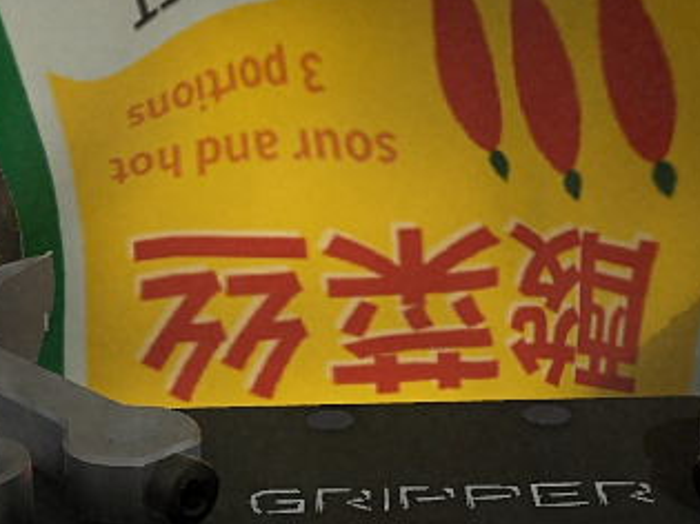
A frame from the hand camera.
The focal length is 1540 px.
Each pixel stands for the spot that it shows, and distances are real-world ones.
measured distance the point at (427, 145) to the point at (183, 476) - 11.9 cm
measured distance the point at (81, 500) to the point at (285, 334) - 12.4 cm
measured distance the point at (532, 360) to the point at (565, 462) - 11.5 cm
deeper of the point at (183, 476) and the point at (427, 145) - the point at (427, 145)
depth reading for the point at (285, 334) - 24.7 cm
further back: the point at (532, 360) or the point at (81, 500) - the point at (532, 360)
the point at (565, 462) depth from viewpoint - 13.3 cm
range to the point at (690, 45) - 21.1 cm
